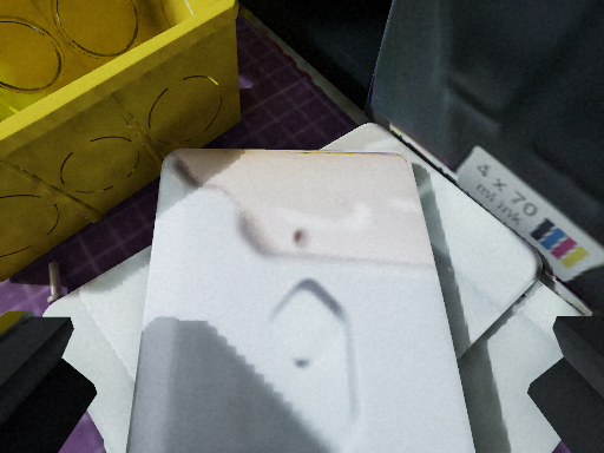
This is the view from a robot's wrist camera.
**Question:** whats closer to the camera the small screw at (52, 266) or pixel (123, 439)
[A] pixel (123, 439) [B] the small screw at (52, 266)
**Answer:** A

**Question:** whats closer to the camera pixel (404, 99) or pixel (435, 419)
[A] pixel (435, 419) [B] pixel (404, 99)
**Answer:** A

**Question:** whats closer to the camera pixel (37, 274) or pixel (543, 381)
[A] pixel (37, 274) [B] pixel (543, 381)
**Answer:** B

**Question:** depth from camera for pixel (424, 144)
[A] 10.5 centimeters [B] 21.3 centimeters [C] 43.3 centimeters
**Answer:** A

